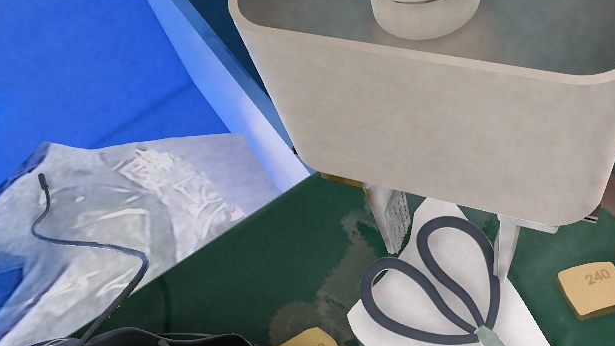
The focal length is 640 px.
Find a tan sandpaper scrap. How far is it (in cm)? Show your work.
Pixel: (598, 293)
Edges: (588, 264), (601, 308)
Size in pixels = sqrt((601 - 588)^2 + (308 - 264)^2) = 46 px
True size ≈ 2.9 cm
Depth = focal length * true size / size in pixels = 640 * 2.9 / 46 = 40.3 cm
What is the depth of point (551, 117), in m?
0.212
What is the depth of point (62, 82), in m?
0.957
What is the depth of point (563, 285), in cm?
38.5
